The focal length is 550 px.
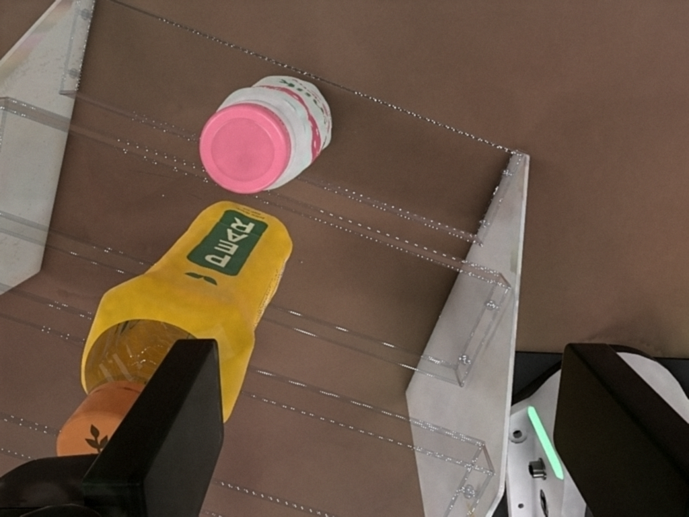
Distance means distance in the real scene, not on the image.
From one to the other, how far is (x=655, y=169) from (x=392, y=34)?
239mm

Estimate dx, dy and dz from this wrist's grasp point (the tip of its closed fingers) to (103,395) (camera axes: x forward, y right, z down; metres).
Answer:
(0.067, -0.083, 0.020)

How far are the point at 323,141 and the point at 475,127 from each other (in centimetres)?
15.7

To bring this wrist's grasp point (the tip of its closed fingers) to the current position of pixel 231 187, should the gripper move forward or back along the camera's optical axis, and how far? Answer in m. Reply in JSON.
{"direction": "forward", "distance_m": 0.150}

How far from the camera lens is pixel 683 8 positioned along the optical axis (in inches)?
16.23

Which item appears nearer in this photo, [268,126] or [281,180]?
[268,126]

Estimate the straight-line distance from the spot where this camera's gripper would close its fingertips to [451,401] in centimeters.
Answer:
30.2

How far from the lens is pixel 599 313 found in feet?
1.59

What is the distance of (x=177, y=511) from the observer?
0.07 meters

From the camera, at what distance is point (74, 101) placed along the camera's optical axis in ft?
1.43

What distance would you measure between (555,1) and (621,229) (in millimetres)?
191

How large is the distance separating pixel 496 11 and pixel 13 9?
0.36 metres

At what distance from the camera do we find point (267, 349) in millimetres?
501

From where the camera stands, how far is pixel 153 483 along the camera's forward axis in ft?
0.21

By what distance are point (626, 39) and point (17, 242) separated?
490 mm

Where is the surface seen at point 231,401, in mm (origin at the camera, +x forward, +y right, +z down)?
(220, -45, 57)

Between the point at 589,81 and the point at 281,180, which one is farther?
the point at 589,81

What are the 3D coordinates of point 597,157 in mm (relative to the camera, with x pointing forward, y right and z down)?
(446, 204, -82)

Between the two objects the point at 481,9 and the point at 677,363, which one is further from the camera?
the point at 677,363

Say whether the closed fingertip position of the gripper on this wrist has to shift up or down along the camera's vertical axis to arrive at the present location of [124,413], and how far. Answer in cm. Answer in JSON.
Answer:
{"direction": "down", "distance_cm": 2.4}

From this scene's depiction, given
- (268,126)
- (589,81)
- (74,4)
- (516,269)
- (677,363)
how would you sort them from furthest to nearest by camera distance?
(677,363)
(589,81)
(74,4)
(516,269)
(268,126)

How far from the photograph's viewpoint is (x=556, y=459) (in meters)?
0.43

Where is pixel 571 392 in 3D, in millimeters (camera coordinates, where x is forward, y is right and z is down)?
(93, 38, 22)

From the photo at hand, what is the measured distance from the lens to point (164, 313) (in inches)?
7.96

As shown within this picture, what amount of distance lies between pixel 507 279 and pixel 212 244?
0.639ft

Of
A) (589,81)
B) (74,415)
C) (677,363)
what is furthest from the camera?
(677,363)

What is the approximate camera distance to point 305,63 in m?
0.43
